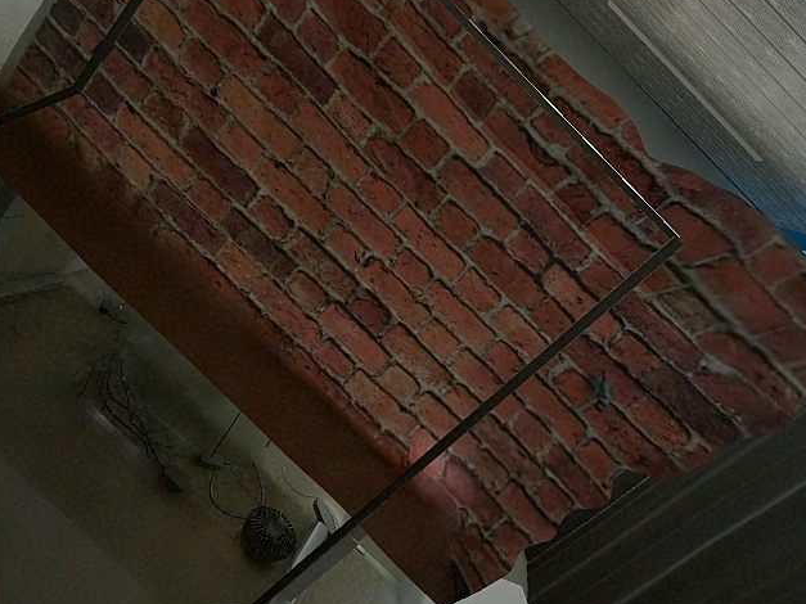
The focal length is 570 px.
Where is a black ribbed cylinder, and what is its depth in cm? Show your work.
Location: (260, 530)
Edge pixels: (246, 516), (287, 557)
Apparent size = √((287 − 246)² + (557 − 516)²) = 58 px
Physical size ≈ 19.8 cm
Distance from the camera = focal length × physical size / apparent size = 570 × 19.8 / 58 = 194.6 cm
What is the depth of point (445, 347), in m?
1.274
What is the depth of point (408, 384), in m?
1.304
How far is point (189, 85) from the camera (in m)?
1.170
